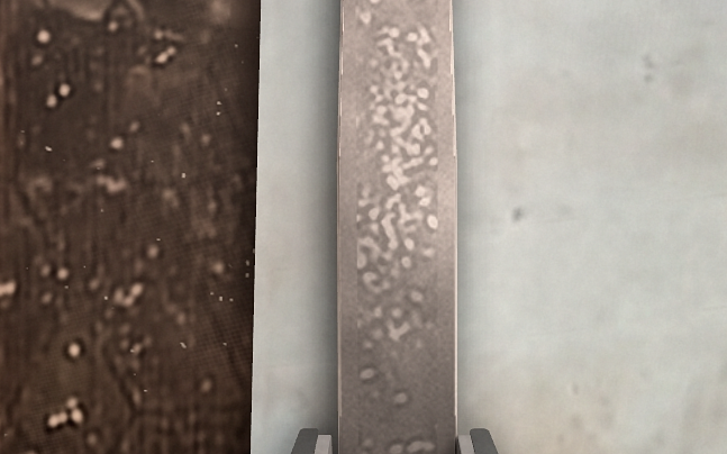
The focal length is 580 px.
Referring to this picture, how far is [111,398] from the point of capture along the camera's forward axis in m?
0.160

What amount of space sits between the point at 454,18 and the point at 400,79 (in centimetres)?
2.6

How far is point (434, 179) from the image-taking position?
12.8 centimetres

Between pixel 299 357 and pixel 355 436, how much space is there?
0.024 meters

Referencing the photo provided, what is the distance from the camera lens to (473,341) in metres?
0.145

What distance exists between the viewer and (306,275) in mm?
143

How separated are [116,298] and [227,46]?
74 millimetres

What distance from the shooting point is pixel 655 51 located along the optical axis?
0.466 feet

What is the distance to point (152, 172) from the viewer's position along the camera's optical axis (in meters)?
0.157

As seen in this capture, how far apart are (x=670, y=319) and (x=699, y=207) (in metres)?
0.030

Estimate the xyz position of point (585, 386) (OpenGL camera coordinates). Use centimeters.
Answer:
(5.7, -4.1, -14.6)

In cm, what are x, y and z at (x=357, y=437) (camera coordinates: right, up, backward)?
(-0.1, -4.8, -13.1)

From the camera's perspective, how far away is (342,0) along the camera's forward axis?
0.128m

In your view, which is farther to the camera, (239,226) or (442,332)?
(239,226)

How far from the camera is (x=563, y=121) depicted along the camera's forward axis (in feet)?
0.467

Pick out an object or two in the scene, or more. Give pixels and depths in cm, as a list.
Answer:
- grey steel flat file (414, 284): 12.9 cm
